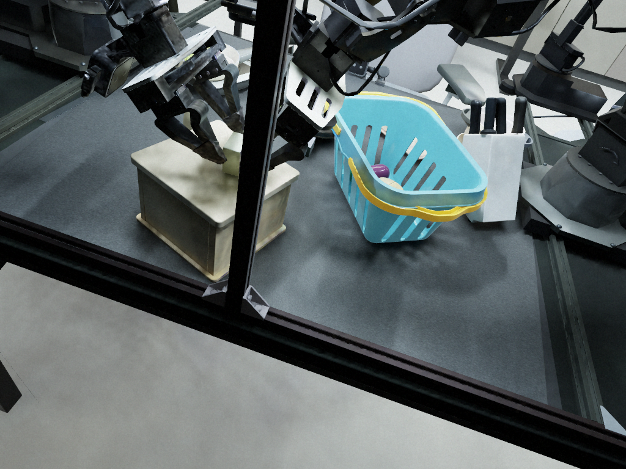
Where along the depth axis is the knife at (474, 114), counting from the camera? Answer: 69 cm.
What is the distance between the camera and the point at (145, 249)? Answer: 55 cm.
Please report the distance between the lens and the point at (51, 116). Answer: 69 cm.
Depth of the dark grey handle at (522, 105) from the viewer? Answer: 67 cm.
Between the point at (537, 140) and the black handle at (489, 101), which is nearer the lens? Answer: The black handle at (489, 101).
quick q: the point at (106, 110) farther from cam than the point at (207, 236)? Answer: Yes.
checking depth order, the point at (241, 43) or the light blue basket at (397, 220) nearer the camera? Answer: The light blue basket at (397, 220).
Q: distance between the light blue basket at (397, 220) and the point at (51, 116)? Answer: 58 cm.
